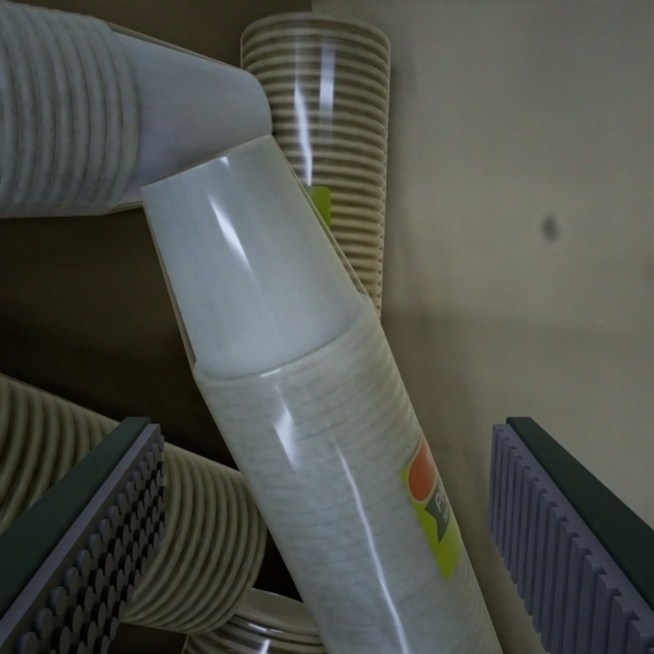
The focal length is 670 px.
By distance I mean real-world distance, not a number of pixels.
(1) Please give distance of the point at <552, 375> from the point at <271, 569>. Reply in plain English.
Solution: Approximately 13.5 cm.
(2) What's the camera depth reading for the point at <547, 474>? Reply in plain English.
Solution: The camera is 10.5 cm from the point at <547, 474>.
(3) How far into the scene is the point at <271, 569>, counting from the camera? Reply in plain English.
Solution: Roughly 26.9 cm.
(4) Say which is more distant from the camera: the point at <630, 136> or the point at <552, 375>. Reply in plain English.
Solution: The point at <552, 375>, it's more distant.
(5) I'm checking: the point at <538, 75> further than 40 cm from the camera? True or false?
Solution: False.
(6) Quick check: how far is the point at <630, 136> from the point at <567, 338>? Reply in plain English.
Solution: Roughly 6.5 cm.
